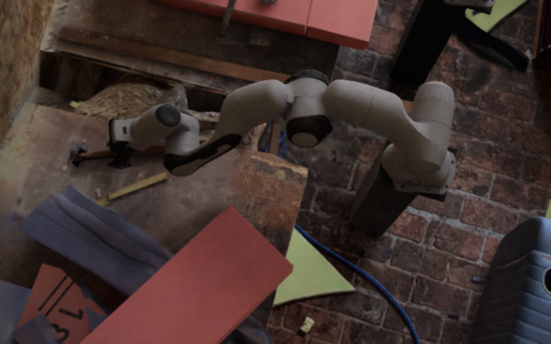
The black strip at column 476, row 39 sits 11.1 feet from the camera.
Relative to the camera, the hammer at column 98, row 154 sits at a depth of 8.0 feet.
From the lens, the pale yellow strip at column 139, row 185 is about 8.0 feet away.
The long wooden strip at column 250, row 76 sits 8.3 feet from the camera.
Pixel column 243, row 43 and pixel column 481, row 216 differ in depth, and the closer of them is pixel column 243, row 43.
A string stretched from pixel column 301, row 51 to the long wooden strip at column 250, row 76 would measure 0.6 feet.
